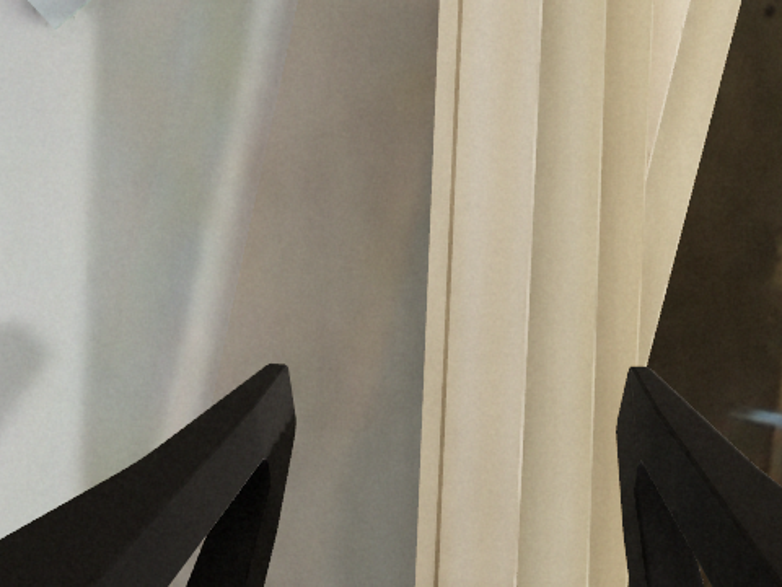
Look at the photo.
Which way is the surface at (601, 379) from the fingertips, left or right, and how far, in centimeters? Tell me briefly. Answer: Close to 3.4 cm to the right.
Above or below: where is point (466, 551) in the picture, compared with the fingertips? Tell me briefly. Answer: Point (466, 551) appears below the fingertips in the picture.
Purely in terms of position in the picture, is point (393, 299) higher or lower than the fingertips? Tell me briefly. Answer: Point (393, 299) is higher in the picture.
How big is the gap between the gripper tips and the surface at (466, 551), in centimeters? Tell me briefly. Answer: Around 5.5 cm, I'd say.
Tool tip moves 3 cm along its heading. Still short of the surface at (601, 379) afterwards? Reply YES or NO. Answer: YES
